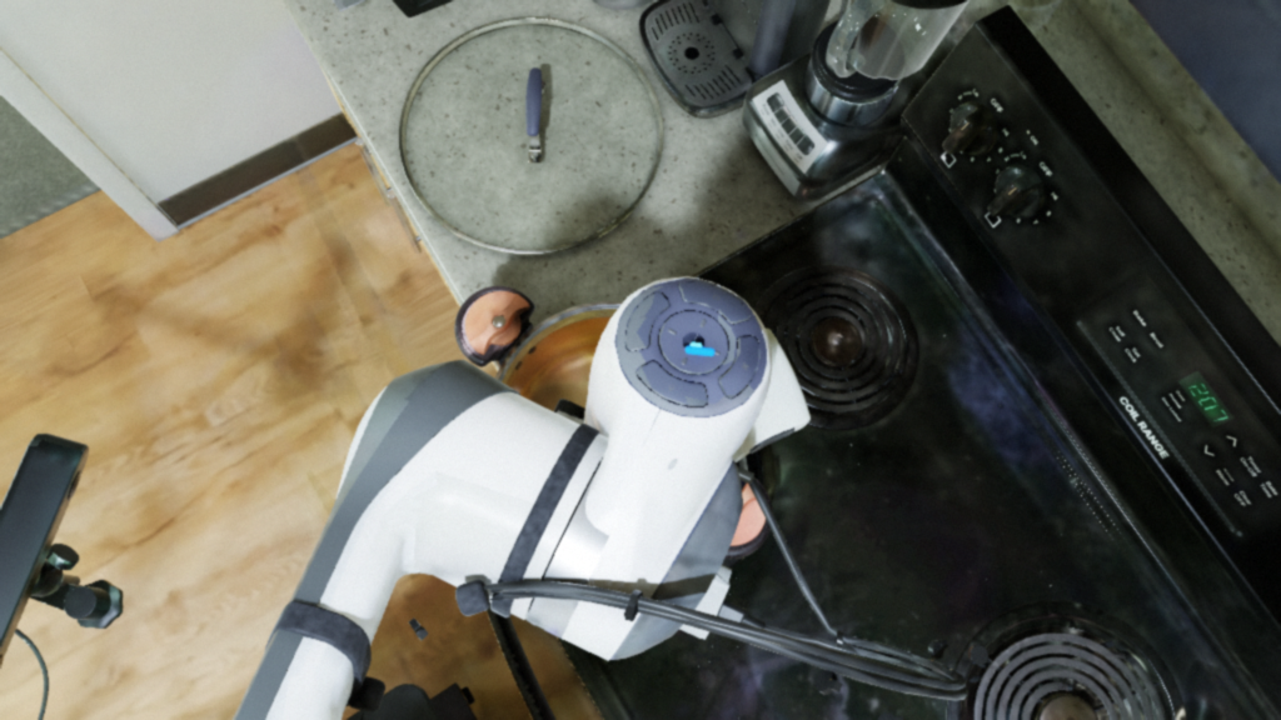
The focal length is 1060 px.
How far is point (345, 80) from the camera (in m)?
1.274
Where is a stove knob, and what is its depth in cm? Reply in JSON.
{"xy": [970, 119], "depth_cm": 95.4}
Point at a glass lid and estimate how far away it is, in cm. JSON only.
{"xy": [548, 181], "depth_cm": 121.8}
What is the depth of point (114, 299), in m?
2.094
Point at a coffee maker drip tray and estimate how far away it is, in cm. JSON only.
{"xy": [674, 38], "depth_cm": 128.2}
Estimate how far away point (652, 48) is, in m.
1.277
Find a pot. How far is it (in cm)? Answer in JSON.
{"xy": [492, 336], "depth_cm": 97.2}
